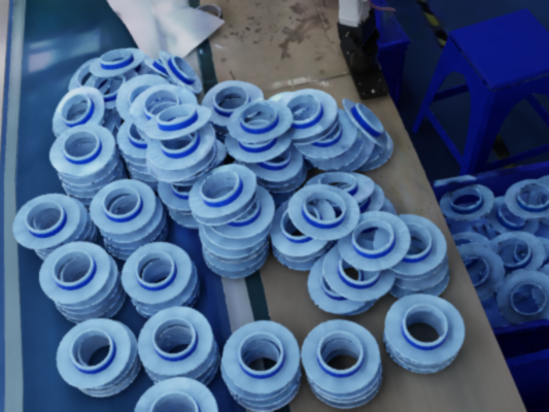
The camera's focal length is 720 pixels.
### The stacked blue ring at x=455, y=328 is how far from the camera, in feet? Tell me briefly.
Roughly 4.1 feet.

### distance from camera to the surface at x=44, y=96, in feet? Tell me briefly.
I'd estimate 5.8 feet.

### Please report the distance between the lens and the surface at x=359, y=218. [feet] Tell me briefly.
Depth: 4.5 feet.

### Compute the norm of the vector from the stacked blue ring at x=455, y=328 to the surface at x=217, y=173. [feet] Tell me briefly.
Roughly 1.7 feet in a straight line.

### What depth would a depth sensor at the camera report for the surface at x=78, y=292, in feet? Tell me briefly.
I'd say 4.3 feet.

